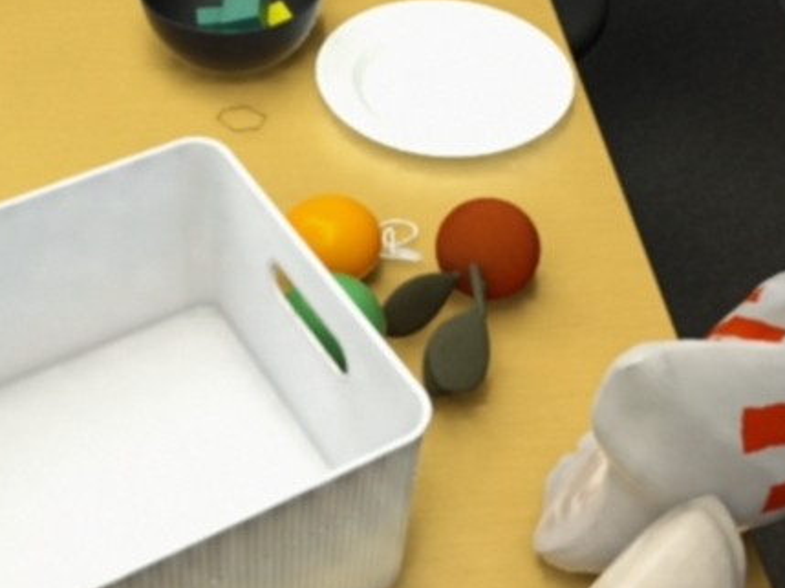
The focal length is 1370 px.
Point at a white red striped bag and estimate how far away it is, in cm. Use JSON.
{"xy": [710, 444], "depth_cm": 72.5}
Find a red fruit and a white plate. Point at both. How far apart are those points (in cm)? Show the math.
Red fruit: at (502, 237), depth: about 98.1 cm
White plate: at (471, 74), depth: about 123.2 cm
Offset across the image: about 13.8 cm
Depth offset = 123.2 - 98.1 = 25.1 cm
Distance = sqrt(offset across the image^2 + depth offset^2) = sqrt(13.8^2 + 25.1^2) = 28.6 cm
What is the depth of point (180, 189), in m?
0.94
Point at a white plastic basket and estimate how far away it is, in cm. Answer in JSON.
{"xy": [92, 381], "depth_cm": 97.1}
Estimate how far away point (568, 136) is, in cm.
116.7
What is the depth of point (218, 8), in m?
1.28
